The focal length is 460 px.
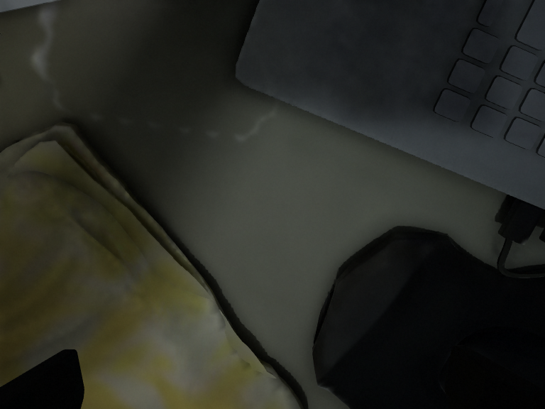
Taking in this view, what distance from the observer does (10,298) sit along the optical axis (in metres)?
0.234

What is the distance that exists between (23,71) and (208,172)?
107mm

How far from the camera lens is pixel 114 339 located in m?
0.253

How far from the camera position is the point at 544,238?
25.3 centimetres

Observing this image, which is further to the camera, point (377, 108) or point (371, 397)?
point (371, 397)

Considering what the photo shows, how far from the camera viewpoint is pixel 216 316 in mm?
264

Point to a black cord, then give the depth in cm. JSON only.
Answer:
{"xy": [502, 265], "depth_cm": 26.1}

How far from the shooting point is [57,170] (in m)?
0.233

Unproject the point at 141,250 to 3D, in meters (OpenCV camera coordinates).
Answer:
(-0.071, 0.025, 0.251)

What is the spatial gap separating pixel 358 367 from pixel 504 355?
0.273 feet

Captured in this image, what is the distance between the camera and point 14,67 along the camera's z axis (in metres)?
0.236

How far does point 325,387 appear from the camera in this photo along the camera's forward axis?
282mm

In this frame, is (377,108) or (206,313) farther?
(206,313)

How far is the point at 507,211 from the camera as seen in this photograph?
0.872 ft

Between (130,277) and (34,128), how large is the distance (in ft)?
0.309

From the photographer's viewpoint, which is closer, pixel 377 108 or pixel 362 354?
pixel 377 108

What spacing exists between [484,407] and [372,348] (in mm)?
173

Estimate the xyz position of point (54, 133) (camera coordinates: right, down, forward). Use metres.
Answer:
(-0.113, -0.037, 0.238)
